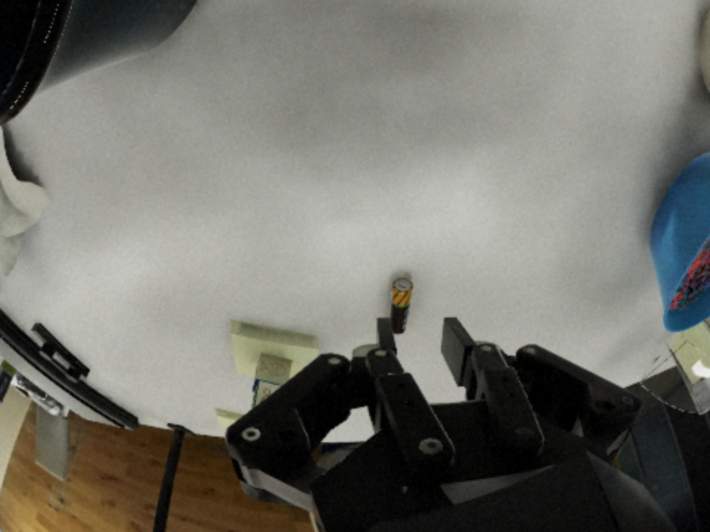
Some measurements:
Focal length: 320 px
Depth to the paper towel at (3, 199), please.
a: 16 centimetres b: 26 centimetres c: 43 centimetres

a

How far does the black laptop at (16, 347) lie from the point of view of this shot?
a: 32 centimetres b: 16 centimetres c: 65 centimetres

a

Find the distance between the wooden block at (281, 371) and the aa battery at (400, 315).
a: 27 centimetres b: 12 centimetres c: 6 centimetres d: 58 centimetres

b

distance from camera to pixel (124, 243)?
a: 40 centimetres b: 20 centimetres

b

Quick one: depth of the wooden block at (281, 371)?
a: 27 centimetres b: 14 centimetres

a

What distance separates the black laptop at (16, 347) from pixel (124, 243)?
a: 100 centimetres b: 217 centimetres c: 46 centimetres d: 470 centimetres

c

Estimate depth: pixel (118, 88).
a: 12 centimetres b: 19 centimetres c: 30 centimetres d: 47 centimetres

a

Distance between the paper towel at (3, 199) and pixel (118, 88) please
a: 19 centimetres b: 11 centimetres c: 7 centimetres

a

